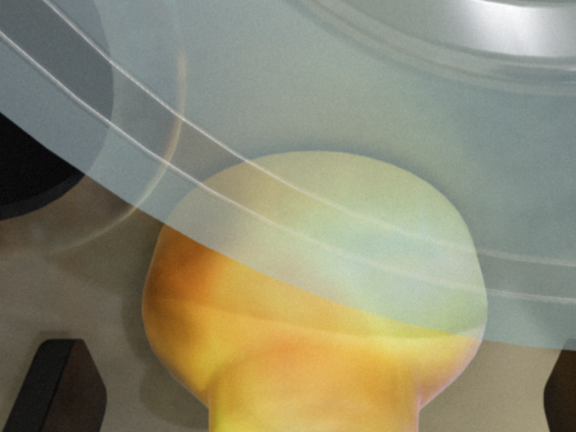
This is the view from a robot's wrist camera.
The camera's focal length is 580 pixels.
Operator: the point at (399,420) vs the point at (120,269), which is further away
Robot: The point at (120,269).
Operator: Between the point at (323,358) and the point at (56,219), how much farther out is the latter? A rough figure will do.
Robot: 0.03 metres.
Operator: What's the distance to the point at (23,302) from the camera position? A rough figure will do.
Robot: 0.14 metres.
